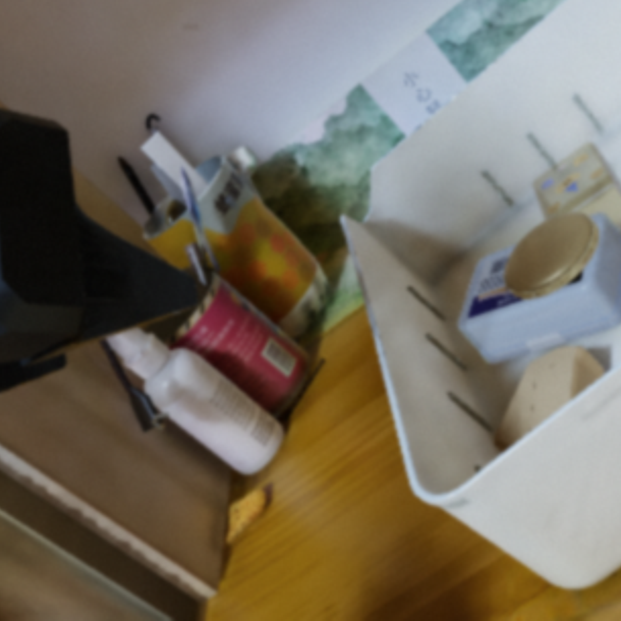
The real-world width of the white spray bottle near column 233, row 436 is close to 4.4 centimeters.
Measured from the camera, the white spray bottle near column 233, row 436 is 60.6 centimeters away.
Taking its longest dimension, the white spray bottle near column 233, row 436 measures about 9.7 centimeters.
